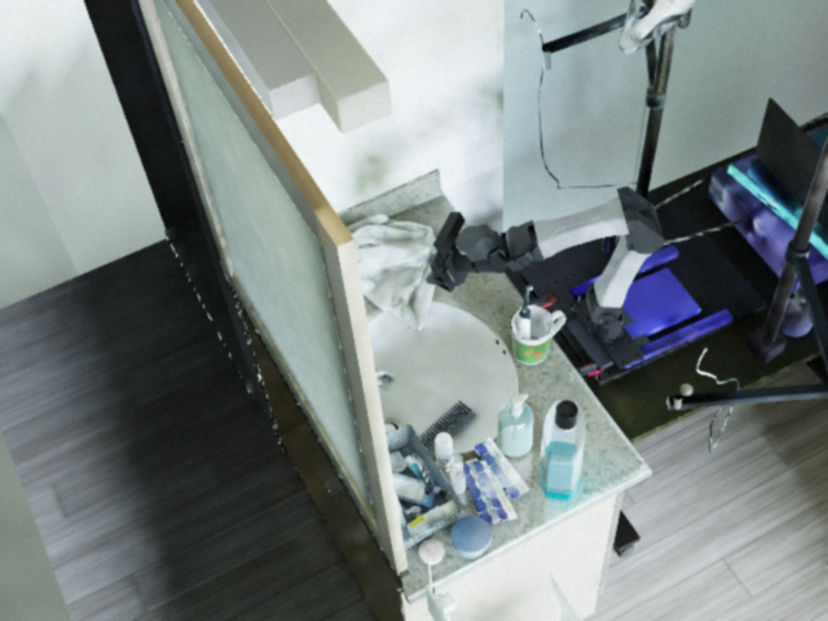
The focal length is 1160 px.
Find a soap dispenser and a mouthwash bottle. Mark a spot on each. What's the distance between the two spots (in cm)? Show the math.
Soap dispenser: pixel (512, 417), depth ≈ 231.1 cm
Mouthwash bottle: pixel (559, 472), depth ≈ 225.9 cm
Difference in the image plane ≈ 13.5 cm
Depth difference = 231.1 − 225.9 = 5.2 cm
Total distance = √(difference in the image plane² + depth difference²) = √(13.5² + 5.2²) = 14.5 cm
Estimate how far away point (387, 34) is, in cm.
238.7
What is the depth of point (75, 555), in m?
3.22
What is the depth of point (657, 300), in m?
2.71
